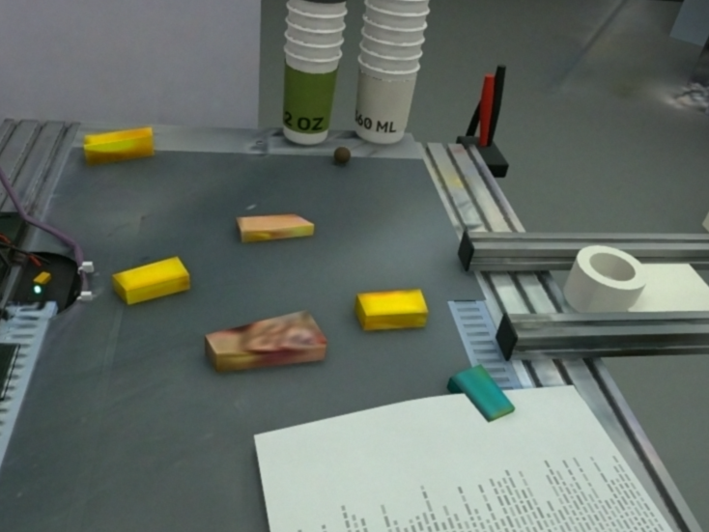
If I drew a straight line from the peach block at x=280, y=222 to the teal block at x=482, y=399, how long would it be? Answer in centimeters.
28.3 cm
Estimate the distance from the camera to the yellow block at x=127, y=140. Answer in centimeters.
73.8 cm
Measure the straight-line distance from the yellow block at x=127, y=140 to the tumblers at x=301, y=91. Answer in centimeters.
21.6 cm
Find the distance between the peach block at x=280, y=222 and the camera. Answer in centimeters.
66.8 cm
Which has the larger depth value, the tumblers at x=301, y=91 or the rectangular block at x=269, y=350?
The tumblers
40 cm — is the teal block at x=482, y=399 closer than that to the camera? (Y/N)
N
